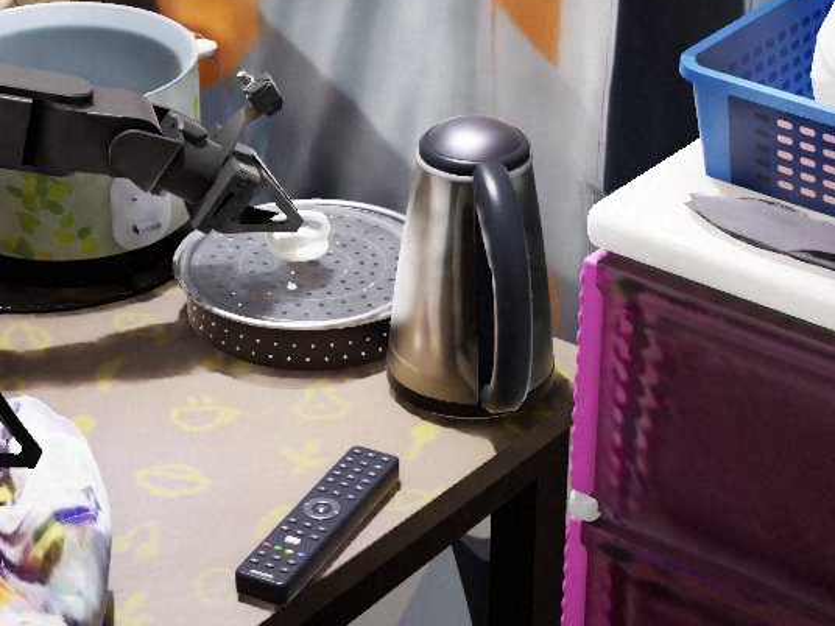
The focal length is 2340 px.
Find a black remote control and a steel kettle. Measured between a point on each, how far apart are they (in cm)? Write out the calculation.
Black remote control: at (293, 548), depth ≈ 178.8 cm
Steel kettle: at (457, 340), depth ≈ 195.2 cm
Gap across the image ≈ 19.6 cm
Depth gap = 195.2 - 178.8 = 16.4 cm
Straight-line distance = sqrt(gap across the image^2 + depth gap^2) = sqrt(19.6^2 + 16.4^2) = 25.6 cm
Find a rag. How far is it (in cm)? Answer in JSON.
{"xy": [803, 229], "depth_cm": 149.4}
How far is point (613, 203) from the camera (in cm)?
155.5
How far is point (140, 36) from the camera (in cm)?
225.7
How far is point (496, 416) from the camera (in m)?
1.99
